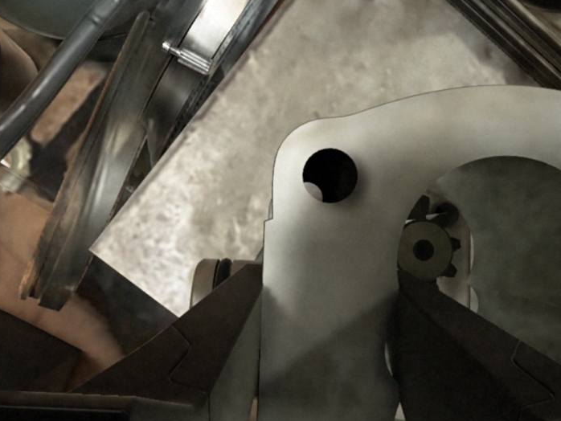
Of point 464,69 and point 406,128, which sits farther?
point 464,69

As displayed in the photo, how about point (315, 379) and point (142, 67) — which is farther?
point (142, 67)

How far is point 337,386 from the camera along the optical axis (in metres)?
0.095

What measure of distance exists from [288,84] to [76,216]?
7.28 inches

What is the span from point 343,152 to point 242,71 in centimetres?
26.1

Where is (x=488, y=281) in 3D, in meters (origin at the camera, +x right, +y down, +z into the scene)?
(0.062, 0.021, 0.151)

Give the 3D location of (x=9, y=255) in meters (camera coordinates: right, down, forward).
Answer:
(-0.375, 0.062, 0.692)

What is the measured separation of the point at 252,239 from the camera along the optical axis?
0.342 metres

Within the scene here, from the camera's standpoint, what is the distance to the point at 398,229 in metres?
0.096

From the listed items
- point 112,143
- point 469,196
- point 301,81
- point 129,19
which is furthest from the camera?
point 129,19

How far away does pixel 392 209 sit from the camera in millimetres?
96

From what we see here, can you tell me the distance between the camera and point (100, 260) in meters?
0.685

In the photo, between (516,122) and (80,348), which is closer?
(516,122)

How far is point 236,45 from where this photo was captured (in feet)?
1.188

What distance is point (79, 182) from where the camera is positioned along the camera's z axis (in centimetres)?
37.1

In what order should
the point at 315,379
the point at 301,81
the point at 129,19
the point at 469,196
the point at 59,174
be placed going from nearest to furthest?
the point at 315,379 → the point at 469,196 → the point at 301,81 → the point at 129,19 → the point at 59,174

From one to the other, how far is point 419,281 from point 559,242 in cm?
4.1

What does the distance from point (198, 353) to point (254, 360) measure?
0.026 m

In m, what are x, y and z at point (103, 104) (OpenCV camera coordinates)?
(-0.131, -0.079, 0.370)

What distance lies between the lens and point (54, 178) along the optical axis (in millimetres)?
693

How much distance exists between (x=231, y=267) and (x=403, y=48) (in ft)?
0.923

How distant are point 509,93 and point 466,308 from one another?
4.3cm

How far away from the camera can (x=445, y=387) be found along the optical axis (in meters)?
0.076
